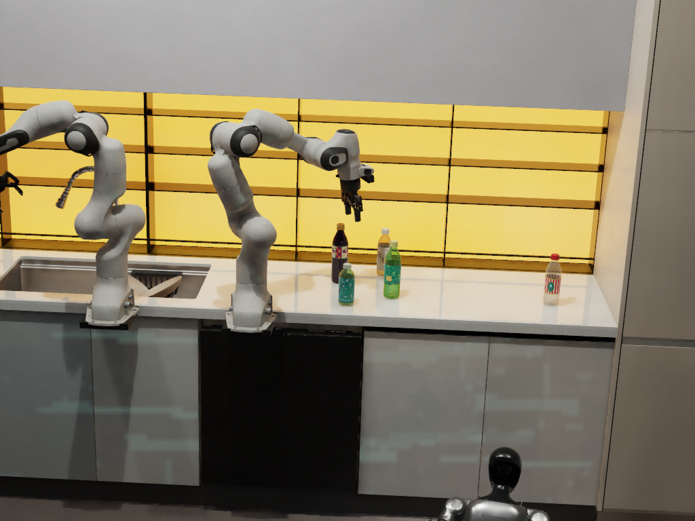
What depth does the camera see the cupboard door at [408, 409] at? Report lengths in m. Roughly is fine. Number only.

4.5

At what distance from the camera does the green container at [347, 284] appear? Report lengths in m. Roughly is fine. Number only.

4.4

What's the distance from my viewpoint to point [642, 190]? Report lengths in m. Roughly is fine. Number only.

4.1

